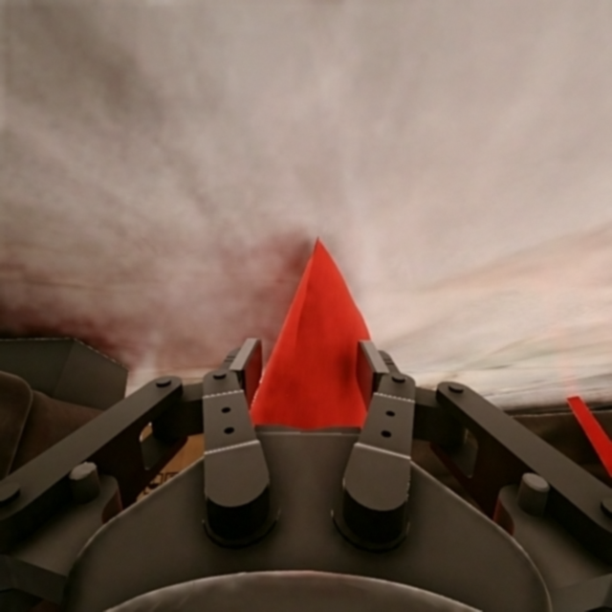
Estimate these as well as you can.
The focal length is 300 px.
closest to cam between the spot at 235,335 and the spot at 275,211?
spot at 275,211

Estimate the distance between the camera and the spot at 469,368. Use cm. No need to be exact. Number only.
49

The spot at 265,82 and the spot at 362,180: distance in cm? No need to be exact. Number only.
6

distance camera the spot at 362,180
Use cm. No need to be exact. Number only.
14

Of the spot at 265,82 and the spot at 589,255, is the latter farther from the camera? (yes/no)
yes

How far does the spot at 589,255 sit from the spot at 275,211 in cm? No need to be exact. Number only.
21

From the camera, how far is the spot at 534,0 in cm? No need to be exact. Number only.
8

